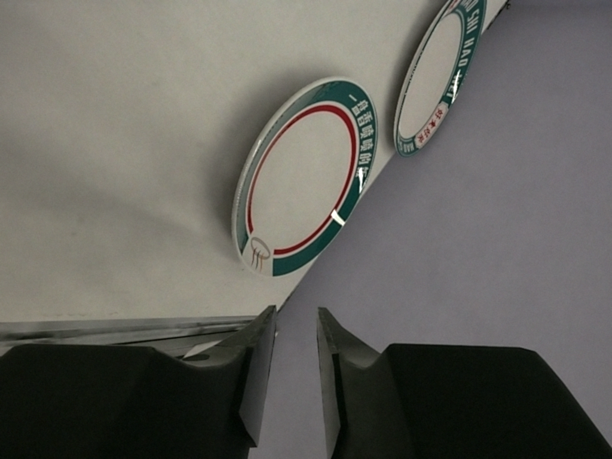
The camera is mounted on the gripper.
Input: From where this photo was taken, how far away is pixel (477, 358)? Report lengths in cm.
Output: 3.0cm
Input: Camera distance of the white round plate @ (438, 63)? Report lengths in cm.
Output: 32.6cm
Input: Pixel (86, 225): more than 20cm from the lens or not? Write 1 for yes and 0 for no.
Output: 0
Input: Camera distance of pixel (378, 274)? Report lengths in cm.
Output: 38.9cm
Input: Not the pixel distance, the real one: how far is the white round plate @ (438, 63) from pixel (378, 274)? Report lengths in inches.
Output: 12.7in
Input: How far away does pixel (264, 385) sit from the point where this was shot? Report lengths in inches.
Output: 4.2in
